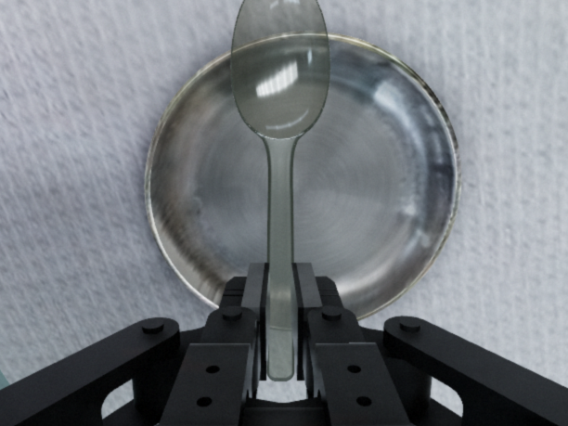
Depth estimate for the surface at <332, 348>, please.
A) 0.04 m
B) 0.06 m
C) 0.09 m
D) 0.02 m
Answer: C
I'm checking: the surface at <561, 310> further than 0.6 m from the camera?
A) No
B) Yes
Answer: A
Of the surface at <398, 96> and the surface at <372, 266>, which one is farther from the camera?
A) the surface at <372, 266>
B) the surface at <398, 96>
Answer: A
